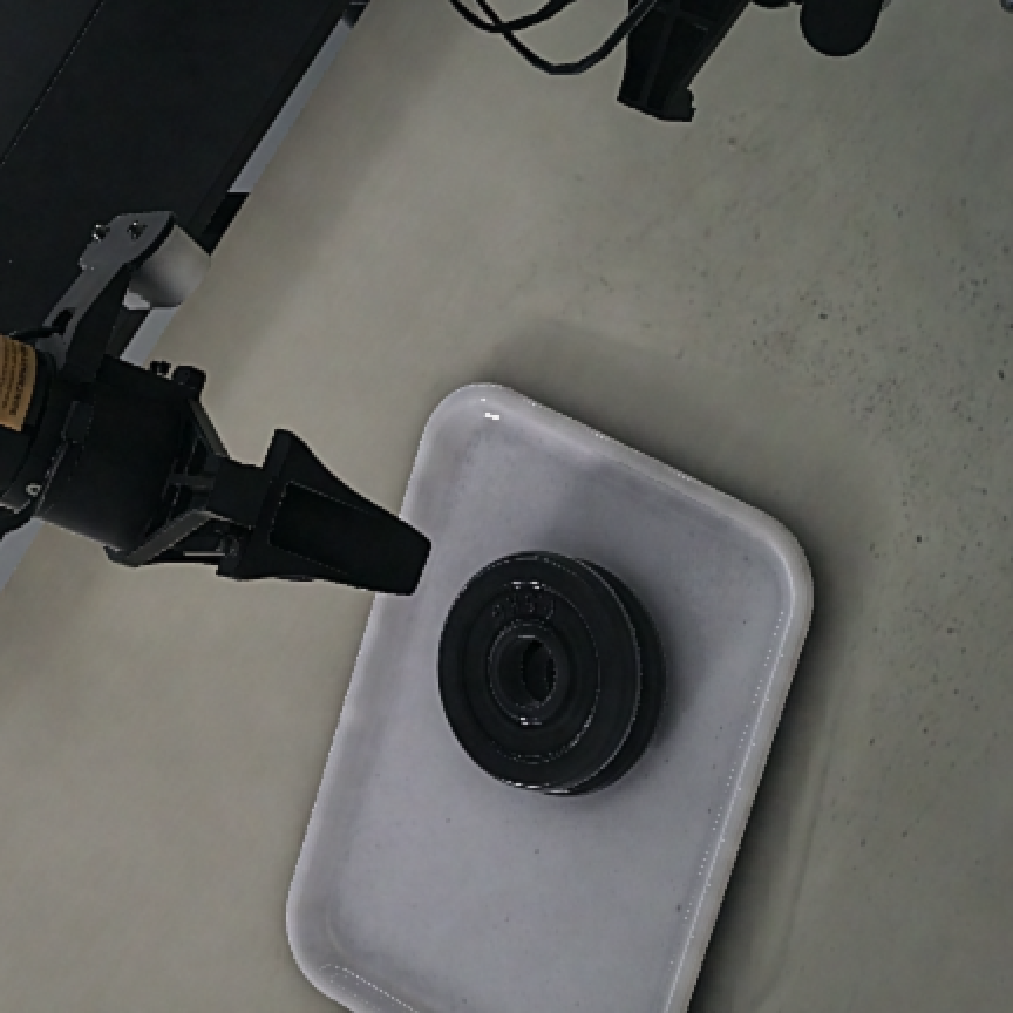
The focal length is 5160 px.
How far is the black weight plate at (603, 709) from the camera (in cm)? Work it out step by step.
Physical size ≈ 9.3 cm
Opposite edges: (538, 551), (538, 791)
Size in pixels = 791 − 551 = 240 px
Depth = focal length × physical size / size in pixels = 5160 × 9.3 / 240 = 200.0 cm
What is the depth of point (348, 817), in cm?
210.1
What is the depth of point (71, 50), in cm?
218.7
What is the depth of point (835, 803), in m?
1.95
